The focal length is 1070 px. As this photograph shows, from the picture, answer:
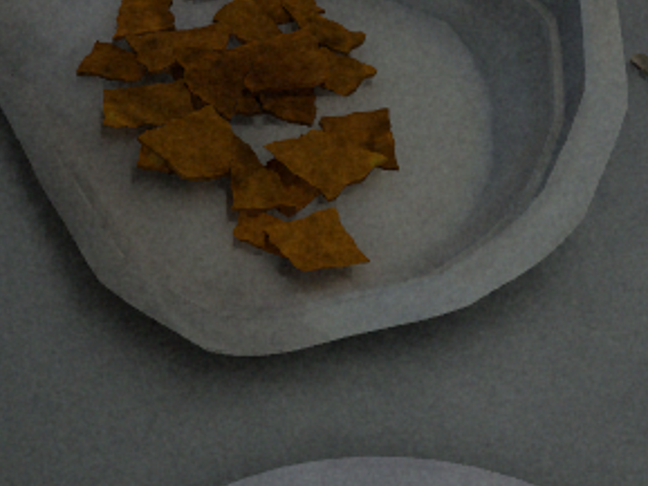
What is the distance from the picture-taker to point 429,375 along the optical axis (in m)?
0.256

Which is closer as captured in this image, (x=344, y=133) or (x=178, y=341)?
(x=178, y=341)

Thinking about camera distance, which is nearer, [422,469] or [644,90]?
[422,469]

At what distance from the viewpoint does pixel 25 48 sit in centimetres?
33.0

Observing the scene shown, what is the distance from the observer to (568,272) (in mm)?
281

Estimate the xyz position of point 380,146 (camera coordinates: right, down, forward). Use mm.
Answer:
(15, -26, 302)

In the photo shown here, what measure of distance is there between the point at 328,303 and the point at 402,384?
0.026 meters

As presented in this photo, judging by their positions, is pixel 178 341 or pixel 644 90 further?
pixel 644 90

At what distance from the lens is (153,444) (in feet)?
0.781

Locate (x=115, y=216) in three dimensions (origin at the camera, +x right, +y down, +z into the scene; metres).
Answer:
(-0.054, -0.007, 0.277)

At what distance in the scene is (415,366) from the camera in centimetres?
25.8

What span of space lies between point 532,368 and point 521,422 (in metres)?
0.016

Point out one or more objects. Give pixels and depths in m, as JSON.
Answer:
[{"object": "corn chip", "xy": [326, 34], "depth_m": 0.336}]

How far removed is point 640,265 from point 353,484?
11.0cm

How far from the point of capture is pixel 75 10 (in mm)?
345

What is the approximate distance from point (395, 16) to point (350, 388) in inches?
5.66

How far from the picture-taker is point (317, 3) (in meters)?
0.352

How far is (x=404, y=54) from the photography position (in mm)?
335
